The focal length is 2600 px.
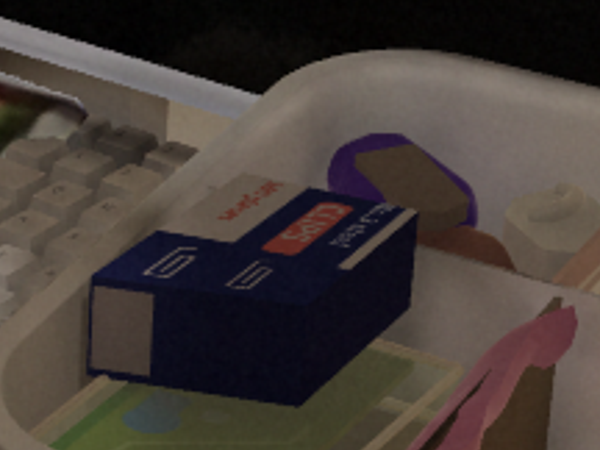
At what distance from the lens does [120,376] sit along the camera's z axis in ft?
1.631

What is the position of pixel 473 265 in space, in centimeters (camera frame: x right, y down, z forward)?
(3.5, 0.8, 52.1)

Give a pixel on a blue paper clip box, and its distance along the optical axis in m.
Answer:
(240, 298), 0.484 m

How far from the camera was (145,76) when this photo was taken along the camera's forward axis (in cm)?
79.3

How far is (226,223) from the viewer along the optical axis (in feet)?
1.668

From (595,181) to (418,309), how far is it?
77mm

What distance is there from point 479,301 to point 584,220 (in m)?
0.049

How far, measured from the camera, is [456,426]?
0.472 m

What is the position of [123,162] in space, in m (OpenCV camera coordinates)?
(-0.055, -0.020, 0.816)

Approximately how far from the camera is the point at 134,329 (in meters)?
0.492

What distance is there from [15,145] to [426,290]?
0.311 m

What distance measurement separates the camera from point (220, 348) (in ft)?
1.603

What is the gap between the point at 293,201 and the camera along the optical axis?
1.693 ft

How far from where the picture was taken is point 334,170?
58.7cm

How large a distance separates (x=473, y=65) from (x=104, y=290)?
138mm
